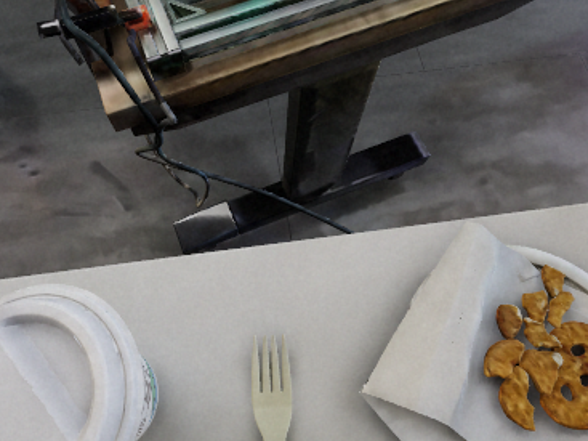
More than 800 millimetres between the camera and the beige fork at pixel x=266, y=406?
Answer: No
I need to know if the pretzel at pixel x=513, y=404 is closer than 150 millimetres to the camera.
Answer: No
How far does pixel x=92, y=178 lie from the point of view of this shot?
Answer: 1281 millimetres
The napkin at pixel x=409, y=377: more than 120 millimetres from the lens or not?
Answer: Yes
